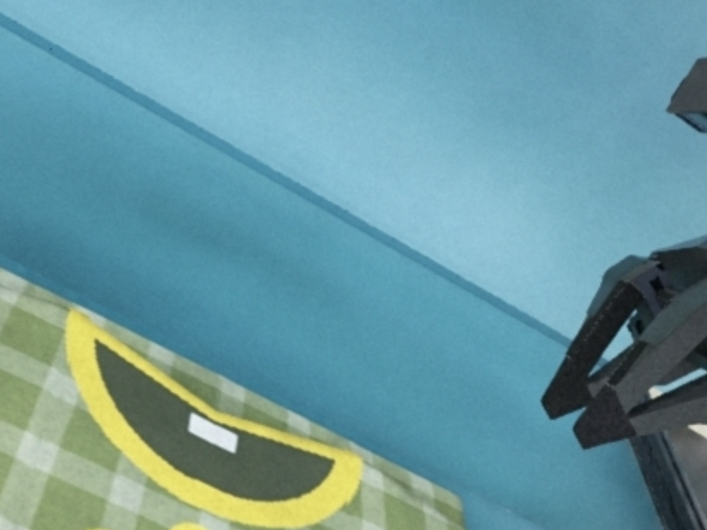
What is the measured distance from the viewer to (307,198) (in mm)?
691

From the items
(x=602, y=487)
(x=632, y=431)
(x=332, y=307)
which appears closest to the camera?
(x=632, y=431)

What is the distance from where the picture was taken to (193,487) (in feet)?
1.313

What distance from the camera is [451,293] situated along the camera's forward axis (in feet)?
2.382

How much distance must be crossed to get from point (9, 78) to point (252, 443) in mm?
305

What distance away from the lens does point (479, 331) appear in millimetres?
720

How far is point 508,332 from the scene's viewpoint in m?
0.739

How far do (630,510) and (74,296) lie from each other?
0.418 m

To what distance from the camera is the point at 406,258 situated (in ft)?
2.355

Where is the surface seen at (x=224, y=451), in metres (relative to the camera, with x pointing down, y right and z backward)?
(0.086, -0.060, -0.431)

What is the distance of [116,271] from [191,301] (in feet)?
0.156

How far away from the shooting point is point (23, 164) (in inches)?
20.75

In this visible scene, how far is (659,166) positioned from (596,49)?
11.1 centimetres

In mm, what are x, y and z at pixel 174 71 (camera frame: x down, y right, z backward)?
(-139, -128, -648)

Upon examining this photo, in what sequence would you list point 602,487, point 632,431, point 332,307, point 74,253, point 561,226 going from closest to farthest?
point 632,431
point 74,253
point 332,307
point 602,487
point 561,226

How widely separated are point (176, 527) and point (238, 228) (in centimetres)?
27.5

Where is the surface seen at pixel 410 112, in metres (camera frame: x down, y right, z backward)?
(-0.113, 0.042, -0.678)

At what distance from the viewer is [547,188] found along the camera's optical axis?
71.2cm

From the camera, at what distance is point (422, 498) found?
1.655ft

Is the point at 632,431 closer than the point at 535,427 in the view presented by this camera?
Yes

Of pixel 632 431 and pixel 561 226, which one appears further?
pixel 561 226

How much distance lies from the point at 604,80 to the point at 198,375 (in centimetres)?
38.1
